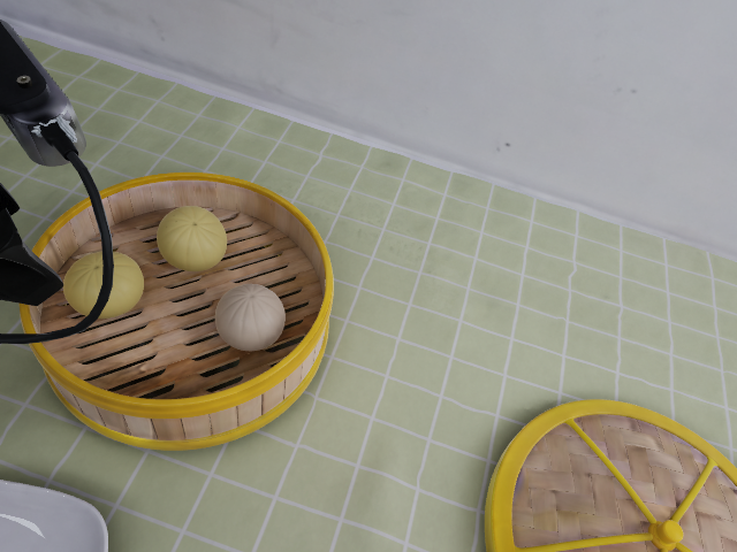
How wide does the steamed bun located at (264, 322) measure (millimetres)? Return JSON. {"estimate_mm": 50}
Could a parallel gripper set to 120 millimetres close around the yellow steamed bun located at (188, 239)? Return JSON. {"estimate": true}
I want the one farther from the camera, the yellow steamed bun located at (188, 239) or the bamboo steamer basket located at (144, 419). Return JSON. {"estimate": "yellow steamed bun"}
